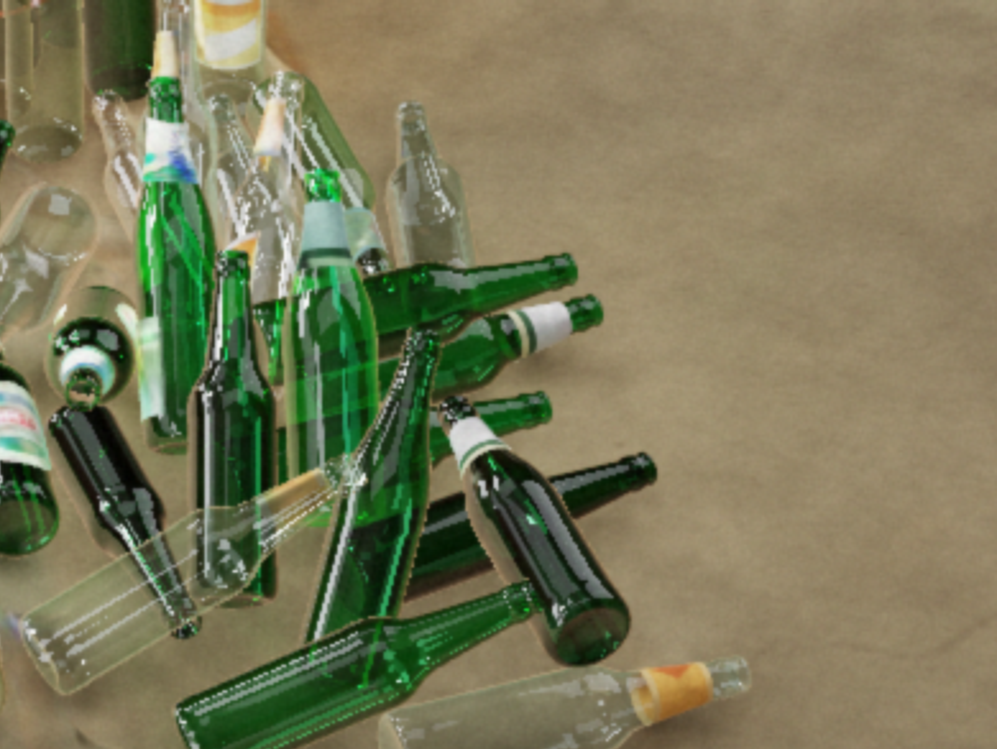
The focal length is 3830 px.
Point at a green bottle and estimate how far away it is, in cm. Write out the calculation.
Location: (515, 504)
Edge pixels: (485, 553), (564, 505)
Apparent span = √((564 - 485)² + (553 - 505)²) = 92 px
True span ≈ 6.5 cm
Depth = focal length · true span / apparent span = 3830 · 6.5 / 92 = 270.6 cm
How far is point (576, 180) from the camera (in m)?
3.170
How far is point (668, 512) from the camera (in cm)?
286.1
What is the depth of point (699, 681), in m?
2.660
